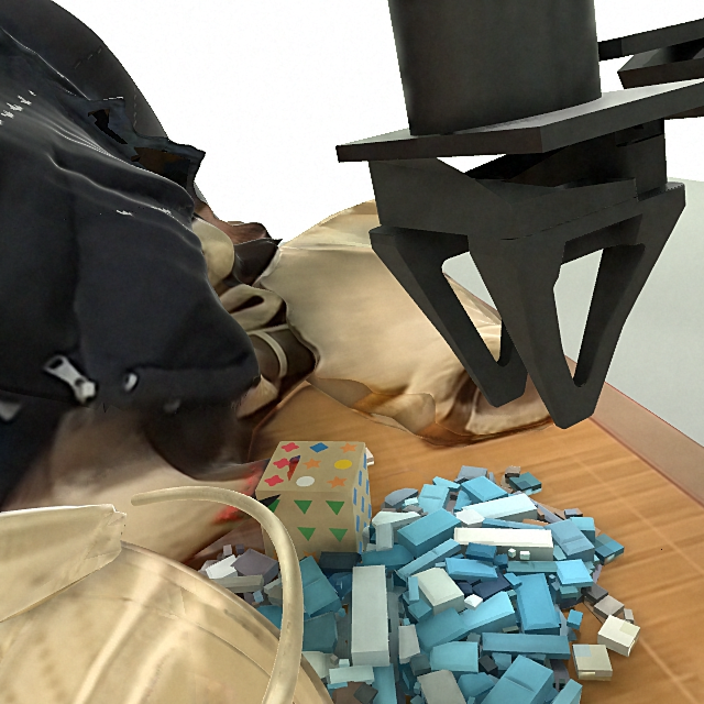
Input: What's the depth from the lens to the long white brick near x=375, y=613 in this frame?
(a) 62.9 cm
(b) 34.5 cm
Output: b
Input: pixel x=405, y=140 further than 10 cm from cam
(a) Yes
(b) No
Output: a
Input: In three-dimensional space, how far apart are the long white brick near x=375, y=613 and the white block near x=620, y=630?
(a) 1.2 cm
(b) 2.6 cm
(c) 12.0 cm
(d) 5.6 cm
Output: c
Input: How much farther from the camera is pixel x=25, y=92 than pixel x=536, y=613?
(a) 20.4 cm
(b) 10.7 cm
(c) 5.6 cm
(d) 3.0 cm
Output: a
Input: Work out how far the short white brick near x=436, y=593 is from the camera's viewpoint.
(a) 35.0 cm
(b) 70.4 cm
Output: a
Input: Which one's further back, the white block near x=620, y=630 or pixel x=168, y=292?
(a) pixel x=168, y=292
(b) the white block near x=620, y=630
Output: a
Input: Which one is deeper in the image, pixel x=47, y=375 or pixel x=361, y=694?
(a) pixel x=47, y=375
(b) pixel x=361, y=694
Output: a
